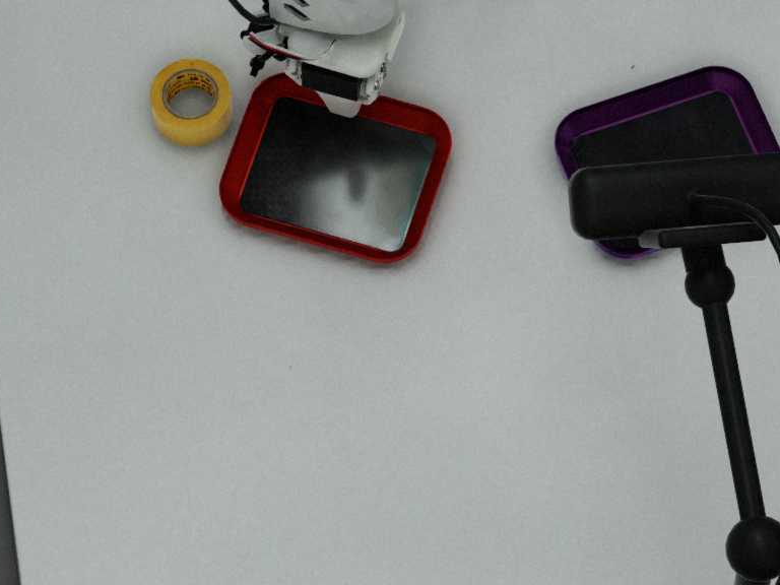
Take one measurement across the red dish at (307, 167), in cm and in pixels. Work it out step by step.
True size ≈ 10.8 cm
Edge pixels: (235, 138), (436, 195)
Size in pixels = √((436 - 235)² + (195 - 138)²) = 209 px
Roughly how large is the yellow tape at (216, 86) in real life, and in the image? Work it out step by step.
True size ≈ 4.5 cm
Edge pixels: (191, 58), (191, 145)
Size in pixels = 145 - 58 = 87 px
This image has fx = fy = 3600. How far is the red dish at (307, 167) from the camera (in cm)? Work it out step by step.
Distance = focal length × true size / size in pixels = 3600 × 10.8 / 209 = 186.0 cm
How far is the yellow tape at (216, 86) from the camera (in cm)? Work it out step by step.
Distance = focal length × true size / size in pixels = 3600 × 4.5 / 87 = 186.2 cm
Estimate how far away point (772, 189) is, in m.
1.415
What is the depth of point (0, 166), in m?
1.857
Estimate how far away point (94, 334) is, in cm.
181.3
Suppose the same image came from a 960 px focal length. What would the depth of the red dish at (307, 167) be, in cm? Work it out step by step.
Distance = focal length × true size / size in pixels = 960 × 10.8 / 209 = 49.6 cm
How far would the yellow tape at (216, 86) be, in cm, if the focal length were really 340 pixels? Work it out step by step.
Distance = focal length × true size / size in pixels = 340 × 4.5 / 87 = 17.6 cm
